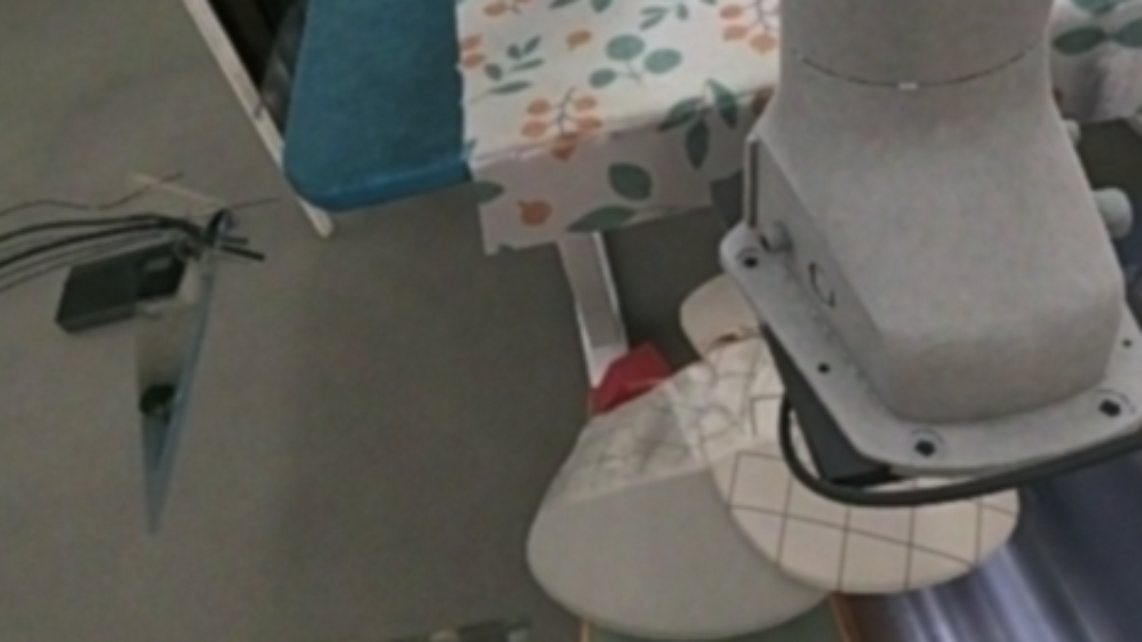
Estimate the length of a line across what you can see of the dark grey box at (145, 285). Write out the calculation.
True size ≈ 29.6 cm
Edge pixels: (56, 308), (200, 272)
Size in the image = √((200 − 56)² + (308 − 272)²) = 148 px
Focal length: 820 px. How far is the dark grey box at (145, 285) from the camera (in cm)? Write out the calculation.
Distance = focal length × true size ÷ size in the image = 820 × 29.6 ÷ 148 = 164.0 cm
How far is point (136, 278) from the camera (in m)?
1.681
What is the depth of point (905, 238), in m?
0.345
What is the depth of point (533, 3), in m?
0.733
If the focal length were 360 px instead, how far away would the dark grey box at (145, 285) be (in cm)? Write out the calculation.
Distance = focal length × true size ÷ size in the image = 360 × 29.6 ÷ 148 = 72.0 cm
